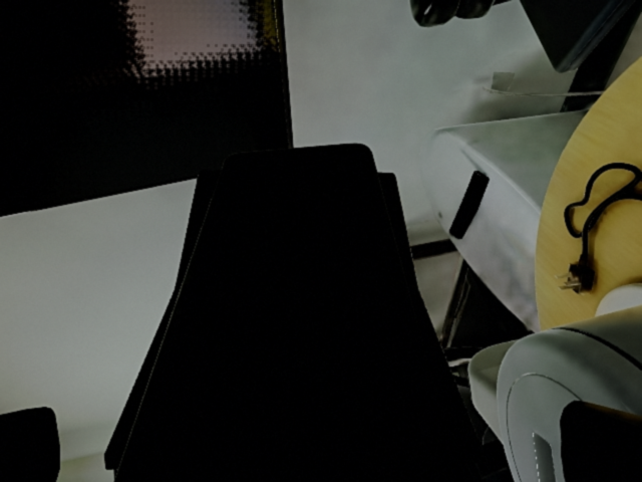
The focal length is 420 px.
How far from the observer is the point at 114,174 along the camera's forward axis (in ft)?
2.76

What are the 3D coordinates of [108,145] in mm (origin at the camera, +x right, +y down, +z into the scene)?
(-370, -167, 741)

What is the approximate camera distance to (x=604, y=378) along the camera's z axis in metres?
0.15

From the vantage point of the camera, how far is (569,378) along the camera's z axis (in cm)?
16.6

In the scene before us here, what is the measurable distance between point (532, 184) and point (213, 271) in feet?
3.60

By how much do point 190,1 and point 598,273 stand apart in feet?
1.85

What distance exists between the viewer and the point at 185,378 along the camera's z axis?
6.9cm

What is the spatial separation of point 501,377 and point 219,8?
0.52 m

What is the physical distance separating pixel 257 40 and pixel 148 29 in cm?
14.1

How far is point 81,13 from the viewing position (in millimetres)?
483

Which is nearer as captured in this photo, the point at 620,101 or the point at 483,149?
the point at 620,101

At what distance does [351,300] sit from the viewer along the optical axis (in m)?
0.08

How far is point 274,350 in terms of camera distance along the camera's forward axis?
2.87 inches

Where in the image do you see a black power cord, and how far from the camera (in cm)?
(580, 279), 48.0 cm

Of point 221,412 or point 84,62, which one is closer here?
point 221,412

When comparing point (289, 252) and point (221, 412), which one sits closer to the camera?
point (221, 412)

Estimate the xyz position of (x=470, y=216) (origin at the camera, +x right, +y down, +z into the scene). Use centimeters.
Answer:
(43.3, -7.1, 122.7)

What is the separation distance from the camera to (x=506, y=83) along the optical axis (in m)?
1.18
